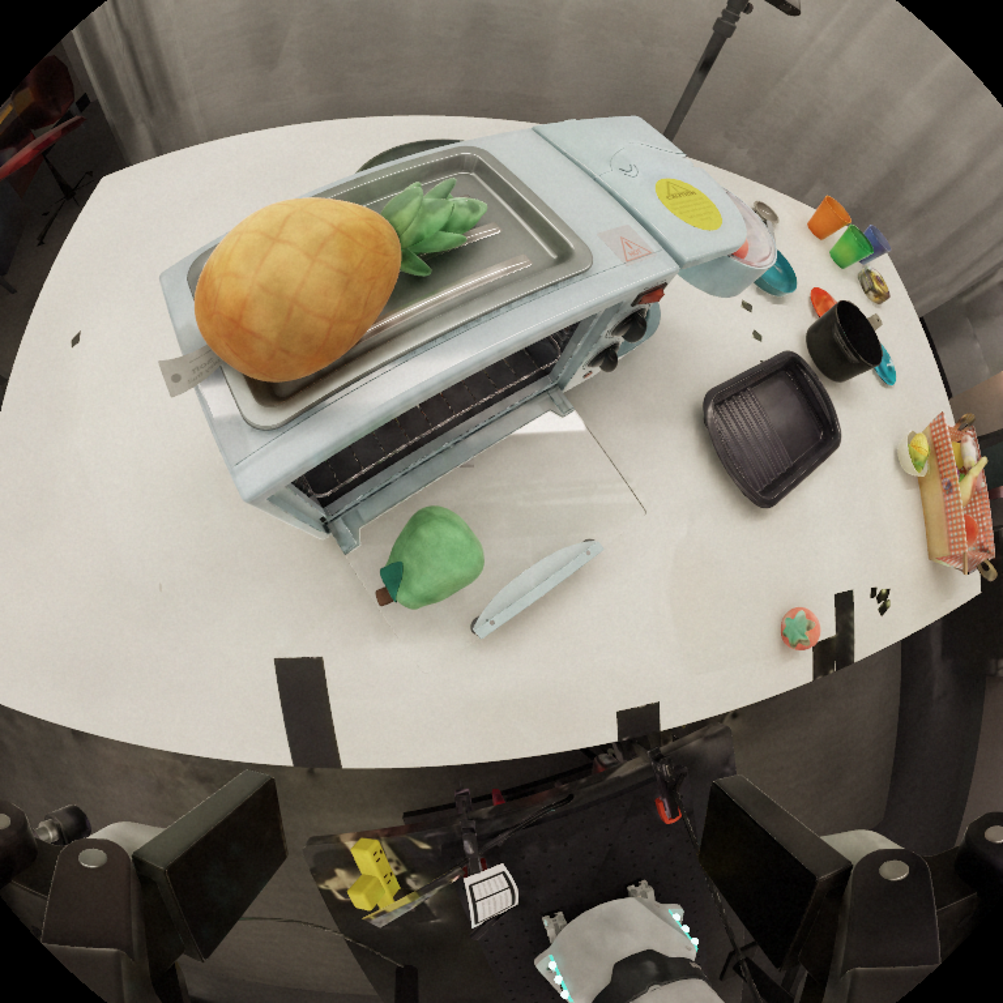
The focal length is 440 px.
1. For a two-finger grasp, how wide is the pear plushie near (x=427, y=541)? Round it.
0.06m
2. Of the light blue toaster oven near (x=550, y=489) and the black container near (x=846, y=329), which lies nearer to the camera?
The light blue toaster oven
